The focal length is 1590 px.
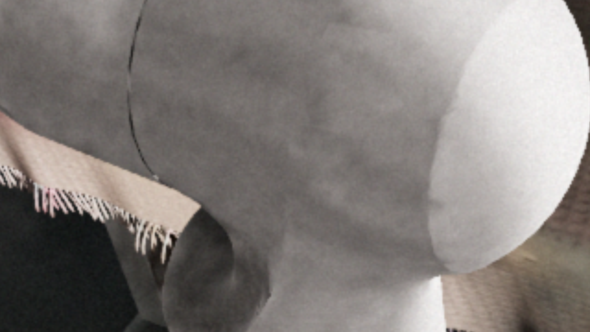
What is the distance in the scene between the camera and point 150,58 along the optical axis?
1.647ft

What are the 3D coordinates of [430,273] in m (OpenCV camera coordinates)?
(0.043, 0.034, 0.504)

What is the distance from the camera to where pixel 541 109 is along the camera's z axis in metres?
0.469

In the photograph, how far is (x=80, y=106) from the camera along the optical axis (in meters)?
0.528

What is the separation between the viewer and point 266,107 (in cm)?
47.9

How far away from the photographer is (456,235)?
475 millimetres

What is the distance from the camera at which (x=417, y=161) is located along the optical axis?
46.1 centimetres

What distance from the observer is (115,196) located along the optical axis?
1145 mm

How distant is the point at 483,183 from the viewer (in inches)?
18.35

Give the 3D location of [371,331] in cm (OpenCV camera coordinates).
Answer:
(2.8, 6.0, 57.5)

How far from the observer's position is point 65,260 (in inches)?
79.59

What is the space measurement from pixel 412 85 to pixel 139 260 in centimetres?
135.3

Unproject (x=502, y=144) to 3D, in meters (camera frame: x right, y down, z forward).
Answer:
(0.061, -0.006, 0.463)

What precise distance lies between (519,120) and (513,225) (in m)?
0.037
